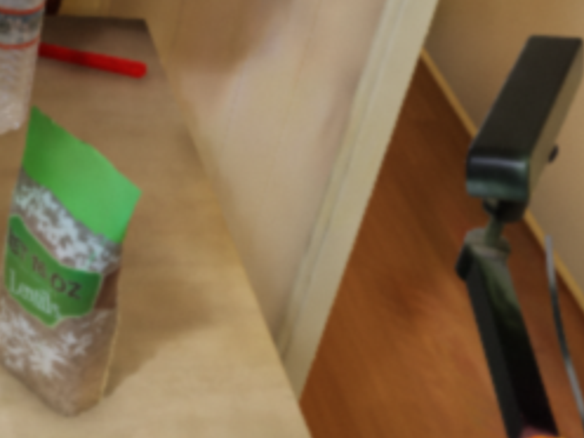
Prompt: Determine whether pixel x=104, y=354 is positioned at a distance of less than 1.8 ft from the camera. Yes or no?
Response: no

Prompt: How far is the water bottle at x=8, y=57 from where the picture was taken? In feet, please. Digits only.
Response: 4.2

Prompt: What's the as-the-crow-flies distance from the green snack bag at x=83, y=229 to the water bottle at x=8, y=57? In feet, please. Digits only.
Response: 1.1

Prompt: I'd like to know how much farther pixel x=354, y=377 is than the green snack bag at x=83, y=229 from where the camera is. In feet, please. Digits only.
Response: 5.1

Prompt: Depth-wise, pixel x=559, y=41 or pixel x=111, y=125: which comes first?
Response: pixel x=559, y=41

Prompt: By how much does the camera's distance to pixel x=349, y=342 exceed its distance to pixel x=95, y=319? In feet, please. Digits only.
Response: 5.2

